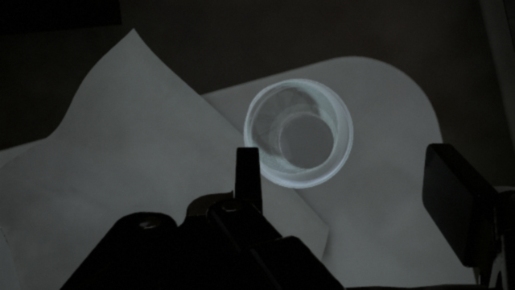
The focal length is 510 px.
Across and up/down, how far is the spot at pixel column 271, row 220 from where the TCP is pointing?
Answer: left: 0.4 inches, down: 6.2 inches
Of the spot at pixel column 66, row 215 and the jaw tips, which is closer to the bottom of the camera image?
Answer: the spot at pixel column 66, row 215
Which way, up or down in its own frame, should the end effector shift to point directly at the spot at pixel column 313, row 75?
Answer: down
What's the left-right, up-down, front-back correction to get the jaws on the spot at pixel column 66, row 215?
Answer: left: 6.0 inches, down: 4.2 inches, forward: 6.0 inches
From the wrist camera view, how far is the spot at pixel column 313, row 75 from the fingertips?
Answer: 11.2 inches
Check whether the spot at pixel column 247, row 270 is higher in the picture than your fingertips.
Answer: no
